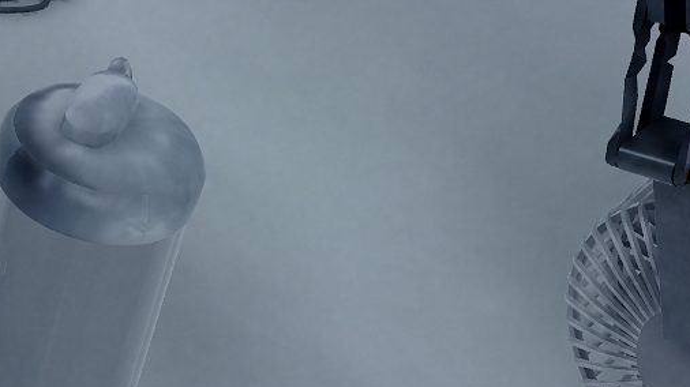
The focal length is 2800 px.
the surface at (619, 220)–the surface at (630, 345) distance ... 4.7 centimetres.
the surface at (648, 209) range from camera ... 100.2 centimetres.
the surface at (630, 345) depth ... 102.4 centimetres.
the surface at (68, 220) depth estimate ... 97.3 centimetres.
point-to-point distance the surface at (612, 354)–the surface at (664, 266) ... 6.6 centimetres.
measured depth of the surface at (612, 354) ... 103.4 centimetres.
viewer distance to the surface at (619, 220) ... 101.4 centimetres.
